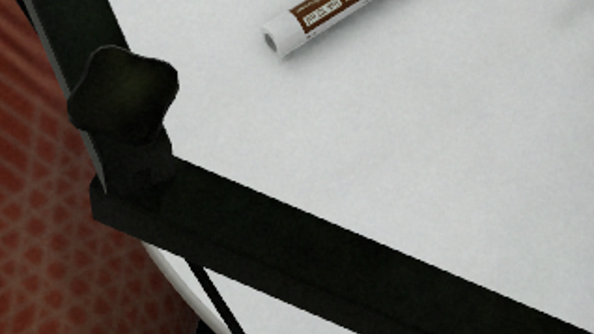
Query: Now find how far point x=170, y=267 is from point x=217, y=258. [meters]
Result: 0.68 meters
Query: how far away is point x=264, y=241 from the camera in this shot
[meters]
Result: 1.21 meters
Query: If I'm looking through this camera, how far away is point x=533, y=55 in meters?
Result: 1.95 meters
